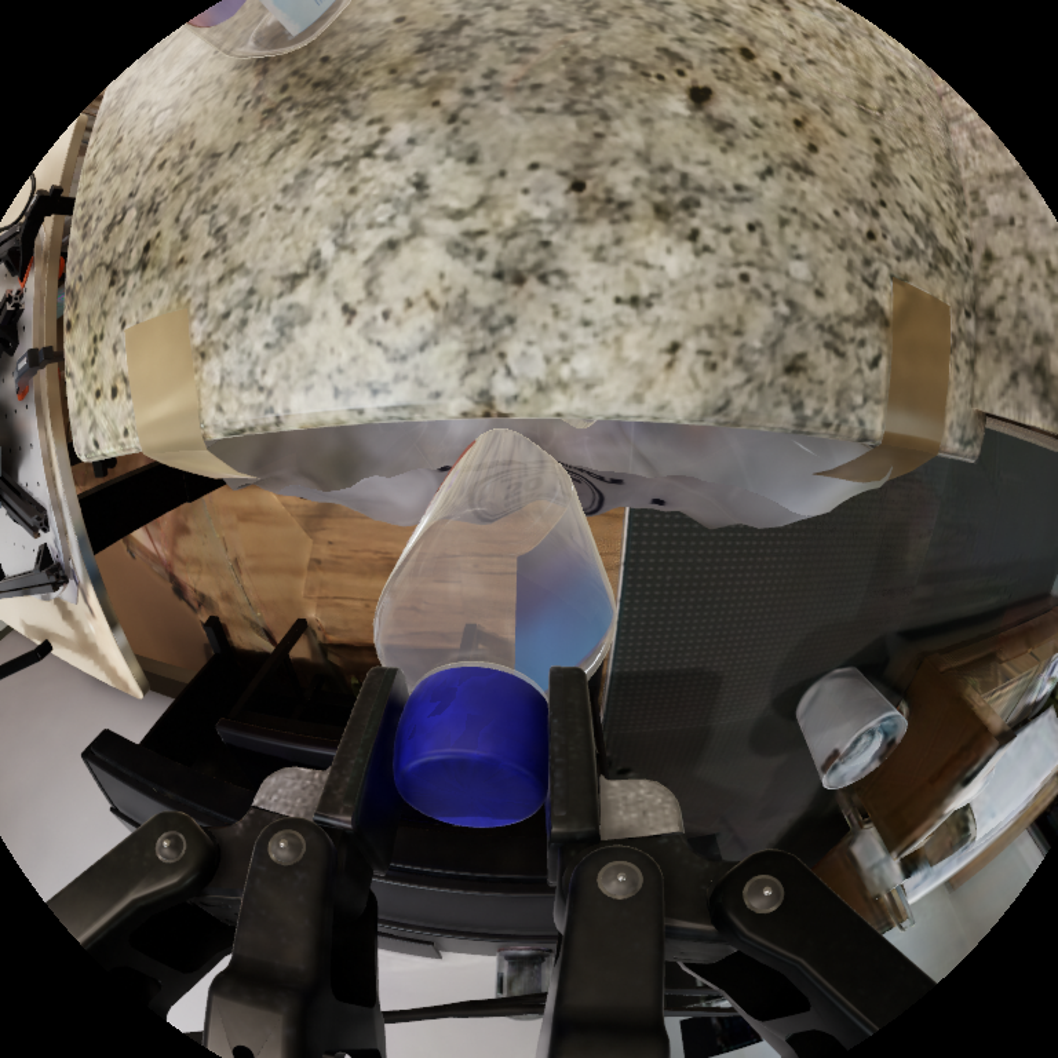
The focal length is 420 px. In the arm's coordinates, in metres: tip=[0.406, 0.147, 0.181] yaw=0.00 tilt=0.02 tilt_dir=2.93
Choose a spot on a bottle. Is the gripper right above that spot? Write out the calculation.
Bottle: at (499, 547)
Going straight down, the gripper lands at: (514, 493)
Gap right in the image ≈ 0.003 m
Gap up in the image ≈ 0.028 m, after correcting for the viewing angle (in raw pixels, the point is below the landing spot)
Image right, in the arm's axes = (cos(yaw), sin(yaw)) = (cos(0.00), sin(0.00)) = (1.000, 0.000)
Image up, in the arm's axes = (-sin(yaw), cos(yaw)) = (0.000, 1.000)
Move = gap right × image right + gap up × image up = 0.003 × (1.000, 0.000) + 0.028 × (0.000, 1.000) = (0.003, 0.028) m
Goal = tip + move = (0.406, 0.147) + (0.003, 0.028) = (0.409, 0.175) m
Length of the move = √(0.003² + 0.028²) = 0.028 m
Lined up (within 0.02 m)? 0.028 ≥ 0.02, so no
